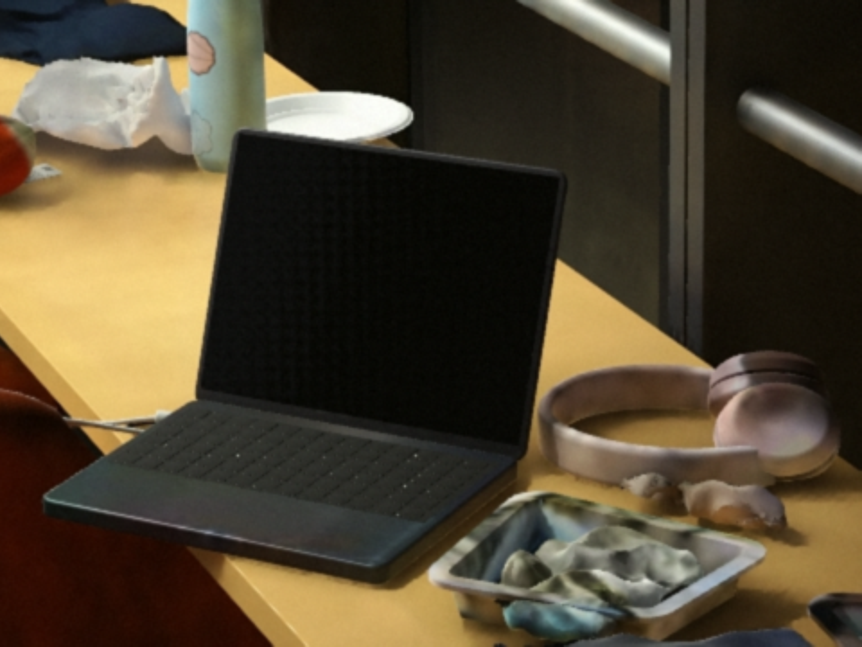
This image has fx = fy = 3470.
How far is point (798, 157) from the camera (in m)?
2.629
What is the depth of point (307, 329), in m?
2.525
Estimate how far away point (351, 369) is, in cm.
250.7
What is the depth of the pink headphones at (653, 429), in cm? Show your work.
Actual size ≈ 20.8 cm
Opposite edges: (539, 441), (834, 411)
Size in the image = √((834 - 539)² + (441 - 411)²) = 297 px
Depth = focal length · actual size / size in the image = 3470 · 20.8 / 297 = 243.0 cm
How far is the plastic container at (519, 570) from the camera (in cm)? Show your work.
Actual size ≈ 17.3 cm
Opposite edges: (456, 544), (716, 605)
Size in the image = √((716 - 456)² + (605 - 544)²) = 267 px
Depth = focal length · actual size / size in the image = 3470 · 17.3 / 267 = 224.8 cm
